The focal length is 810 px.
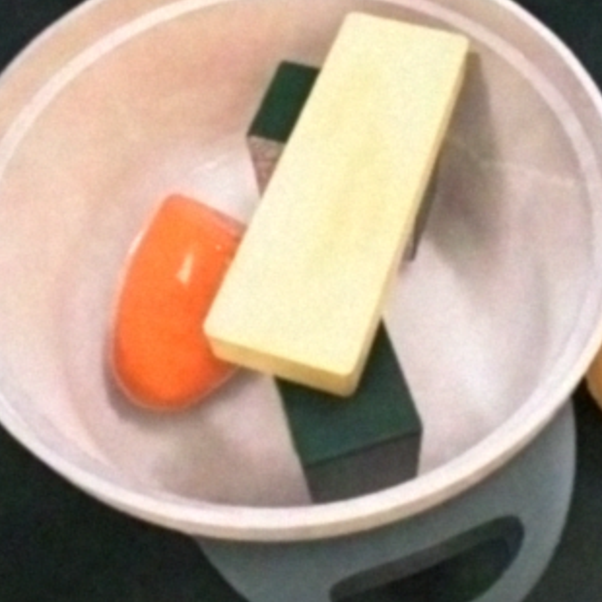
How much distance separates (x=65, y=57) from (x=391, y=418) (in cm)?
9.5

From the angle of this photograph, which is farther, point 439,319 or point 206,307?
point 439,319

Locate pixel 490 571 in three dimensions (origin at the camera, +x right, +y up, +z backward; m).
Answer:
(0.037, -0.053, -0.160)

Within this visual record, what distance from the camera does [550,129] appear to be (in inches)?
6.05

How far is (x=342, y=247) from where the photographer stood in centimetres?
13.6

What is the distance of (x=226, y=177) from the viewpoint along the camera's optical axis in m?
0.204

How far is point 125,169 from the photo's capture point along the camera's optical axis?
0.191 m

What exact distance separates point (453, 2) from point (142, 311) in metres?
0.088

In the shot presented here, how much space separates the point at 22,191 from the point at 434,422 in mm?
95

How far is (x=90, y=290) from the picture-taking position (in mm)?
188

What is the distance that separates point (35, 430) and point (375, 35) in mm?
95

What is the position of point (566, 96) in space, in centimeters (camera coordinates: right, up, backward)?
(5.0, 3.9, -14.9)

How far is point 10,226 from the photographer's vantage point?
0.515 feet

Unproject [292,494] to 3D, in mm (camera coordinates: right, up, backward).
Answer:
(-1, -39, -167)

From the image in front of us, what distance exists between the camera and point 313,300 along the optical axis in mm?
132

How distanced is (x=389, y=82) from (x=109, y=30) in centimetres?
5.9

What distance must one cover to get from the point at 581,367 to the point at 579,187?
0.044 metres

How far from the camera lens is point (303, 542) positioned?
0.391ft

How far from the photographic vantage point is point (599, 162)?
0.466ft
